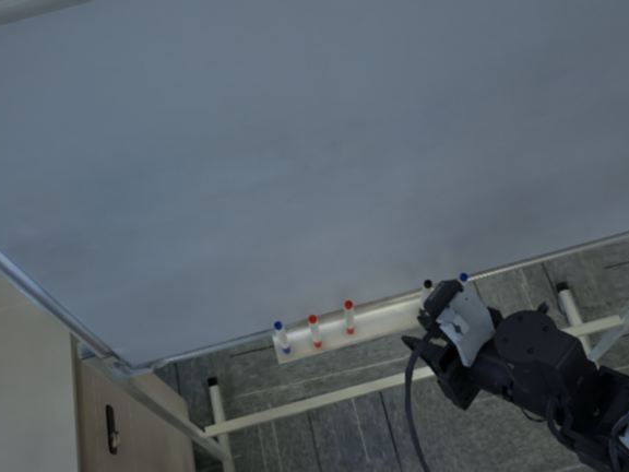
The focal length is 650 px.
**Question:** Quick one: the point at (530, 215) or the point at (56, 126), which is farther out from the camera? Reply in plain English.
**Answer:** The point at (530, 215) lies farther out.

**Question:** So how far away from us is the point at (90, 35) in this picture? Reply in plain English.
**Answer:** About 38.7cm from the camera.

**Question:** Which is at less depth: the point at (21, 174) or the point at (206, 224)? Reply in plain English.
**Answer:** I'd say the point at (21, 174).

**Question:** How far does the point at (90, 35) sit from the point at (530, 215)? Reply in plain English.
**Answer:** Around 55.7cm.

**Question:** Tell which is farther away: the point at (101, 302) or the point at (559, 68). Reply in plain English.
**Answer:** It's the point at (101, 302).

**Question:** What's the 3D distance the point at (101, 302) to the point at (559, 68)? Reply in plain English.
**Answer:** My estimate is 49.6cm.

